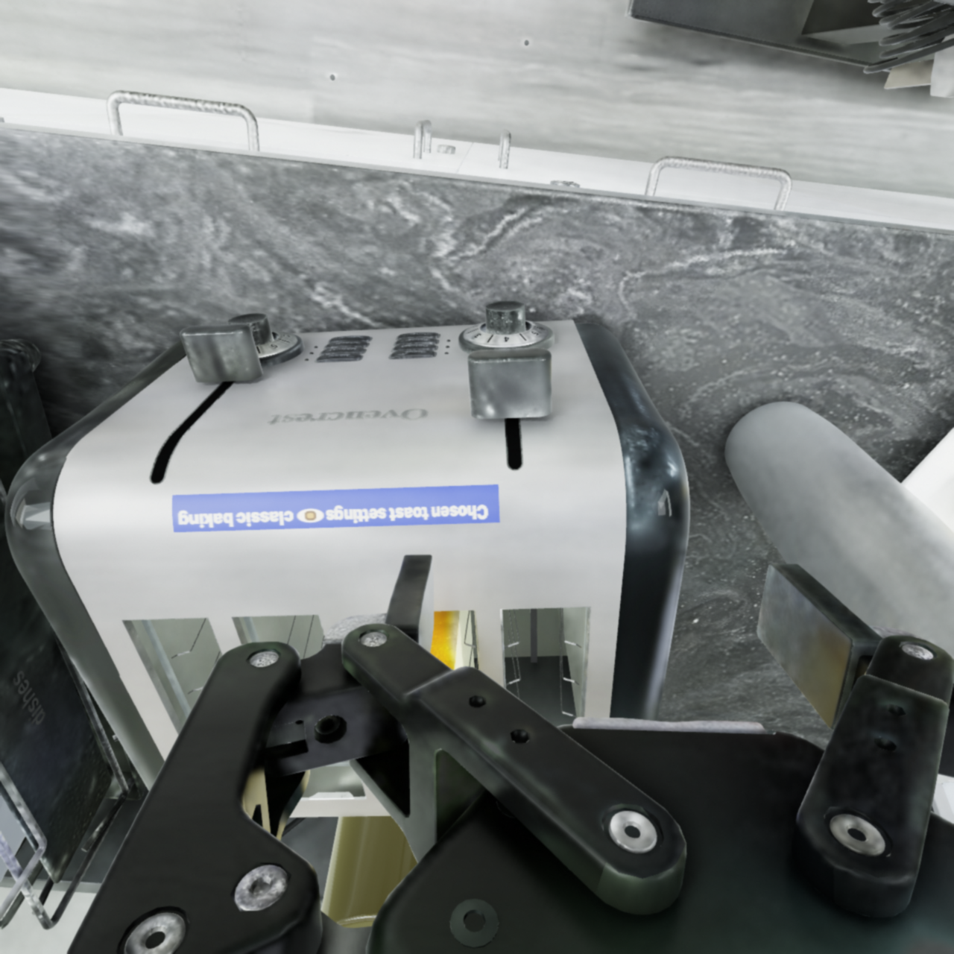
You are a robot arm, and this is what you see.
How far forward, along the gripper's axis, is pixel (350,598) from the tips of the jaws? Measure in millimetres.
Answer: 66
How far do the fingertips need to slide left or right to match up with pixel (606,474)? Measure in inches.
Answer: right 0.7
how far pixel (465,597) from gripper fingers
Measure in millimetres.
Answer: 88
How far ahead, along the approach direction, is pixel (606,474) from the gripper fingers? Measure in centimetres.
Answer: 6.4
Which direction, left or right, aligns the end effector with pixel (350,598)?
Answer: left
